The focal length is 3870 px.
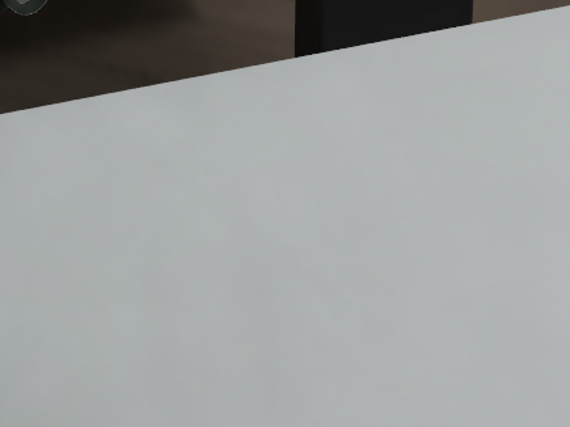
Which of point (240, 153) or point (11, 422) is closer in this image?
point (11, 422)

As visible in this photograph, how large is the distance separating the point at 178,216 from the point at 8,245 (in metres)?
0.065

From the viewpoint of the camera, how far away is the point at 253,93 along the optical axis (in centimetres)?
151.3

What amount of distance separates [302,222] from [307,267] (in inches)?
1.15

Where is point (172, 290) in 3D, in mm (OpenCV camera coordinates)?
(-41, 28, 1407)

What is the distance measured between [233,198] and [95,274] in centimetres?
7.0

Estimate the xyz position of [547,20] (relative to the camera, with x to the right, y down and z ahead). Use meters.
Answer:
(0.105, -0.078, 1.559)

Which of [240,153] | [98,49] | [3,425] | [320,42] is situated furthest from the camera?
[98,49]

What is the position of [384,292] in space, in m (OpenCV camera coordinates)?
(0.036, 0.029, 1.406)

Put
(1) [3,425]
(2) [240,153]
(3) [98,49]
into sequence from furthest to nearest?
(3) [98,49], (2) [240,153], (1) [3,425]

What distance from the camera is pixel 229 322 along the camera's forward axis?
1.391m

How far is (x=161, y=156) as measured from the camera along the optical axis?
1477mm

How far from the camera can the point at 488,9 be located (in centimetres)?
296.3

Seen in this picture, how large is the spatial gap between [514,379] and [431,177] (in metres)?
0.127

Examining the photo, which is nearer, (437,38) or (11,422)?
(11,422)

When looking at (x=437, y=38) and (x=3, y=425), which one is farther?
(x=437, y=38)

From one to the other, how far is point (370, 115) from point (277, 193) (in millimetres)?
64

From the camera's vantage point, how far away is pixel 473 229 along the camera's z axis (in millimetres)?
1439

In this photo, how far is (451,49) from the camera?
1.541 metres

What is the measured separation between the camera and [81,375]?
1365mm

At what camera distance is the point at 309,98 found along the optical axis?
1510 millimetres

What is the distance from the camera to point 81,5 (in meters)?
2.961

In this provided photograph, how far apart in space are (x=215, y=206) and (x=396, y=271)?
7.8 centimetres
